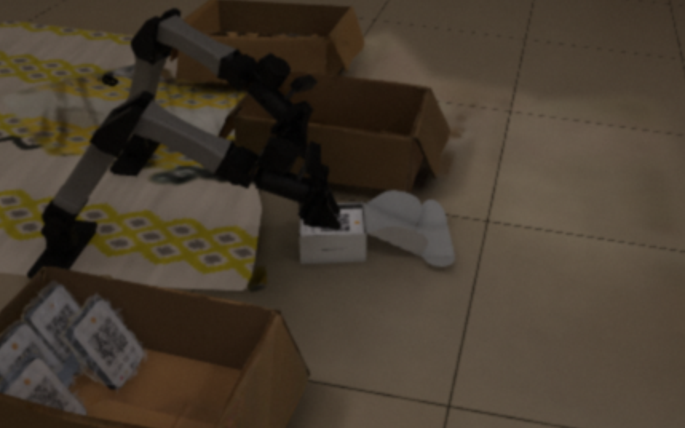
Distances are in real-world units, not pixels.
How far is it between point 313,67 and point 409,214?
0.758m

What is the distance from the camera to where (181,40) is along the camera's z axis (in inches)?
72.74

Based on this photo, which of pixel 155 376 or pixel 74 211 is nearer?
pixel 155 376

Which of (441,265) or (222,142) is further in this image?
(441,265)

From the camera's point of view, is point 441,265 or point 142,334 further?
point 441,265

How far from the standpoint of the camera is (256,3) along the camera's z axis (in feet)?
8.773

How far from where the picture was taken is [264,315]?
145.2 cm

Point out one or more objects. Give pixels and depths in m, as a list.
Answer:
- brown carton (213, 416): 1.462 m
- white cardboard box (380, 217): 1.866 m

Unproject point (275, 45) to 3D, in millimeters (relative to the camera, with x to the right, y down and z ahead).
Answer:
(-211, -533, 2434)

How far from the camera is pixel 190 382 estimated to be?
1.527 m

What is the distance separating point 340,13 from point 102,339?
1.543 metres

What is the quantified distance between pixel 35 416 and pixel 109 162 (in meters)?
0.565

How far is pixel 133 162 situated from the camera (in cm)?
214.0

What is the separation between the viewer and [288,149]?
161.9 centimetres

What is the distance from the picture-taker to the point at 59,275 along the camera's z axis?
155.7 cm

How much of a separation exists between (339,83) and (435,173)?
0.433m

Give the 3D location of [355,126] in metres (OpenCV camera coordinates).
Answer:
(0.038, -0.262, 2.302)

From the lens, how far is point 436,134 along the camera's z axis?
2.105 m
